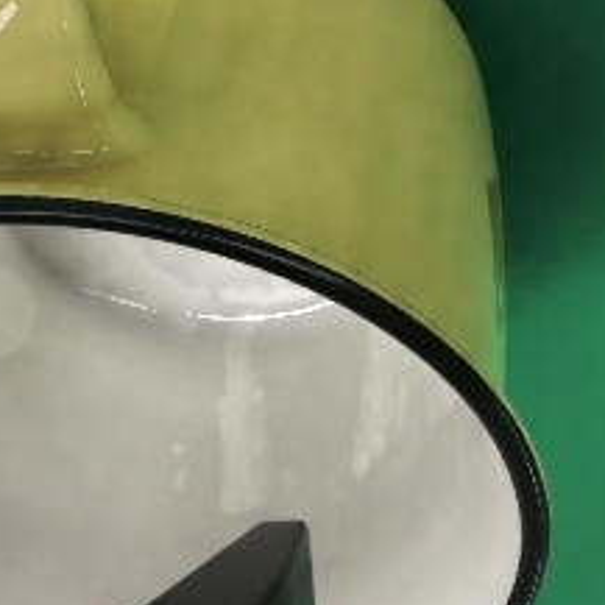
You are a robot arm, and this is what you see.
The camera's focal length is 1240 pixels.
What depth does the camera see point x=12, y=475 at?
18.8 centimetres
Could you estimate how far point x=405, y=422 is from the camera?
18.4 centimetres
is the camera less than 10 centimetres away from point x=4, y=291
no
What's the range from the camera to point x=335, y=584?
17.3 centimetres
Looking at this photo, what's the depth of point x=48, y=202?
10.7 centimetres
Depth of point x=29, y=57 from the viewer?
11.0 centimetres
